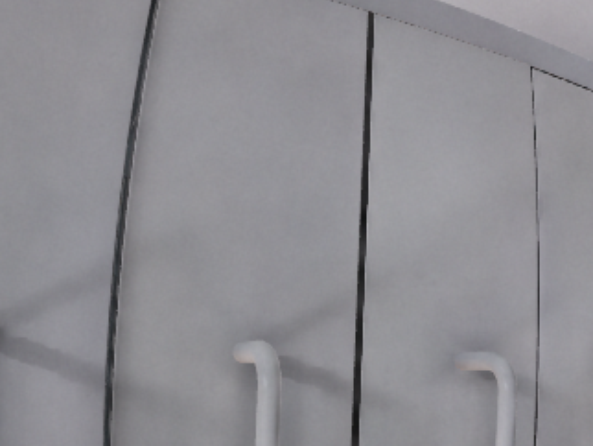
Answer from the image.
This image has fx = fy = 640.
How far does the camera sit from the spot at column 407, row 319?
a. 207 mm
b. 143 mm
a. 207 mm
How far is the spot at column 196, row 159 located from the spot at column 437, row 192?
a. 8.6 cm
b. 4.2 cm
a. 8.6 cm
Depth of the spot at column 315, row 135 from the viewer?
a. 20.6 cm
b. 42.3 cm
a. 20.6 cm
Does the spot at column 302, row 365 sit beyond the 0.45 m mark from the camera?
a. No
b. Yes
a. No
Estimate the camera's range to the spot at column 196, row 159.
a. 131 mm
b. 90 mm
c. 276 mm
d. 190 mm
d. 190 mm
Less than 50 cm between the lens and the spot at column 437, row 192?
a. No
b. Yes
b. Yes
